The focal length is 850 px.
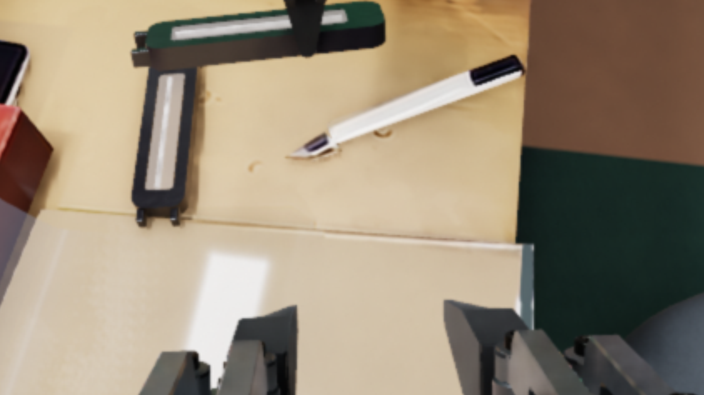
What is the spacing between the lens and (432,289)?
1.527 feet

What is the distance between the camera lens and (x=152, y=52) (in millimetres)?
398

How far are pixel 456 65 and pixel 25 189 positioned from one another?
0.27 m

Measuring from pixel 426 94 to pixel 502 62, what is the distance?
2.10 inches

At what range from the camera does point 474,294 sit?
0.46m

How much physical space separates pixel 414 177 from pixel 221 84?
0.14m

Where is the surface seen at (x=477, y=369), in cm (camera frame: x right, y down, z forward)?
(2.6, 3.6, 17.9)

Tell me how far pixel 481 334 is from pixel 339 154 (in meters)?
0.34

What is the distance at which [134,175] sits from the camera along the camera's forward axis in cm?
49.6

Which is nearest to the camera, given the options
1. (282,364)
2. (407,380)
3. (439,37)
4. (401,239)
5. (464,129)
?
(282,364)

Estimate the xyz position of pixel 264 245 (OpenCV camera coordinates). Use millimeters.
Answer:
(-50, 27, 483)

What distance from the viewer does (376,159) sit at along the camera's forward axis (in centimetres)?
51.2

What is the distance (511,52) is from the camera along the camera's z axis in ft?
1.78

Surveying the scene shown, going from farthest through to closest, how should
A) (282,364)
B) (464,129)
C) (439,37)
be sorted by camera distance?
1. (439,37)
2. (464,129)
3. (282,364)

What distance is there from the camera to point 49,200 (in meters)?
0.51

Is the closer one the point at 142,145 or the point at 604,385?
the point at 604,385

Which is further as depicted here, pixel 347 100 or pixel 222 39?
pixel 347 100

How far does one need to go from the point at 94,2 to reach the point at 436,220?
0.938 ft

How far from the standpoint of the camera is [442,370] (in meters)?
0.44

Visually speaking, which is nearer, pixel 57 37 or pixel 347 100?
pixel 347 100

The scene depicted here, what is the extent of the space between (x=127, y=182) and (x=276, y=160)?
0.299 feet

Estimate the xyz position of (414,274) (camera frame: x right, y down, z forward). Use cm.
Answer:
(3.4, 4.2, 47.0)

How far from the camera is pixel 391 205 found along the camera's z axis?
1.629 feet
